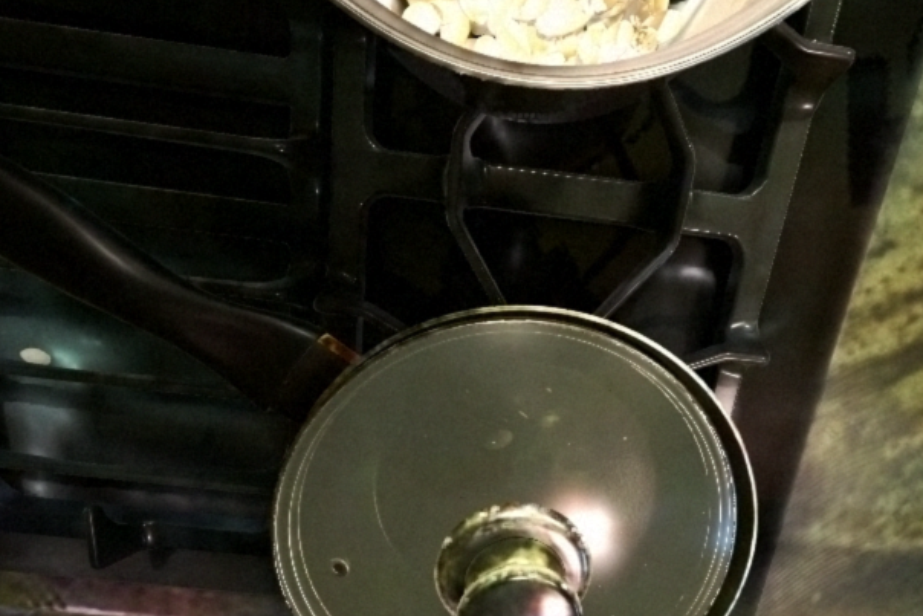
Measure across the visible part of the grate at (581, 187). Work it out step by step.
Physical span ≈ 22.6 cm
Endpoints: (330, 181), (791, 193)
Span in the image = √((791 − 330)² + (193 − 181)²) = 461 px
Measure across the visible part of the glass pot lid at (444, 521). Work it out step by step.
Physical span ≈ 18.9 cm
Endpoints: (270, 521), (736, 521)
Span in the image = 736 − 270 = 466 px
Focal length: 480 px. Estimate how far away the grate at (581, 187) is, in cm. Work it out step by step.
Distance = focal length × physical span ÷ span in the image = 480 × 22.6 ÷ 461 = 23.5 cm
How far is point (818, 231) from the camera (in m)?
0.266
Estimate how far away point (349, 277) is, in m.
0.243
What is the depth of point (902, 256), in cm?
27.0
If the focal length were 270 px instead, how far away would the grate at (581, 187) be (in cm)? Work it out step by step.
Distance = focal length × physical span ÷ span in the image = 270 × 22.6 ÷ 461 = 13.2 cm
